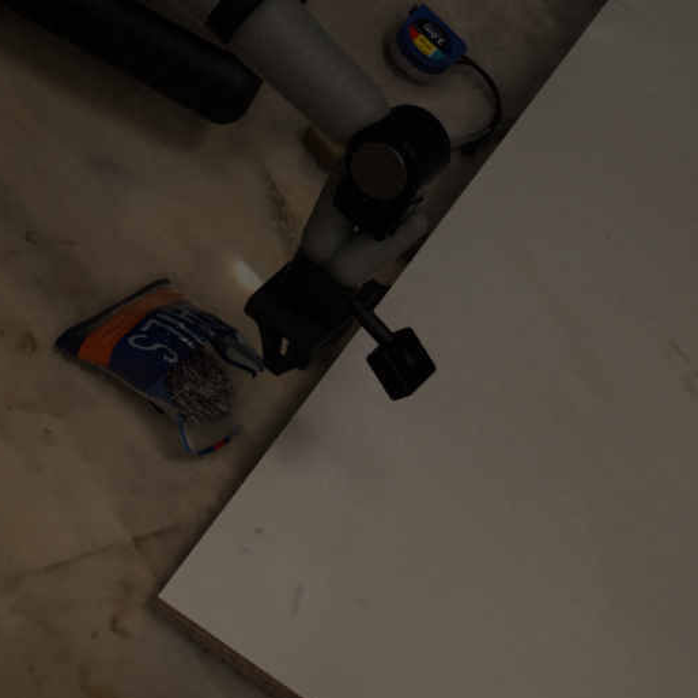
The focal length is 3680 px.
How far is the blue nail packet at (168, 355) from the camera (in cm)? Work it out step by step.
Physical size ≈ 13.8 cm
Edges: (109, 307), (240, 414)
Size in the image = sqrt((240 - 109)^2 + (414 - 307)^2) = 169 px
Depth = focal length * physical size / size in the image = 3680 * 13.8 / 169 = 300.5 cm
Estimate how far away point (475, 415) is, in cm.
300.8
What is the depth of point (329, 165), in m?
3.173
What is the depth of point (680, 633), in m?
2.965
